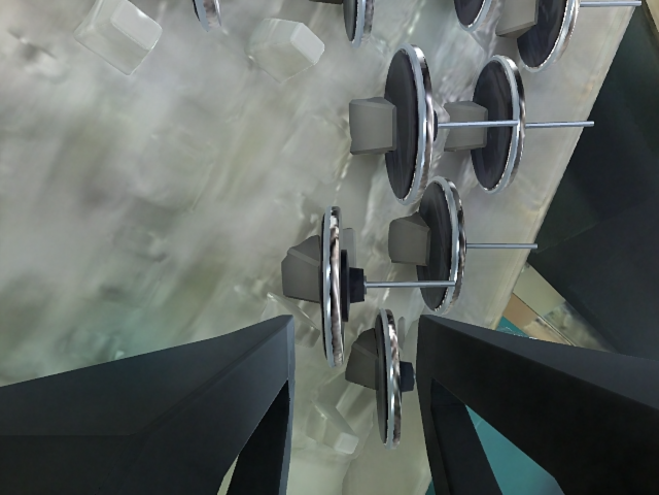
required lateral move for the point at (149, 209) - left
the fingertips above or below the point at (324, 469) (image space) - above
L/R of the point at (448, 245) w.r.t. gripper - right
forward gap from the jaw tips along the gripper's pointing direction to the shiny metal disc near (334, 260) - 0.4 in
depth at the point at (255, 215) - 5.1 in
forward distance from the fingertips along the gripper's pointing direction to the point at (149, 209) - 0.7 in
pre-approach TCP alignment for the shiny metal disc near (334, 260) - 0.2 in left, 0.6 in up
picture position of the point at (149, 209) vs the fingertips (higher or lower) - higher
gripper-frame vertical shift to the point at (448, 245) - 0.4 in up
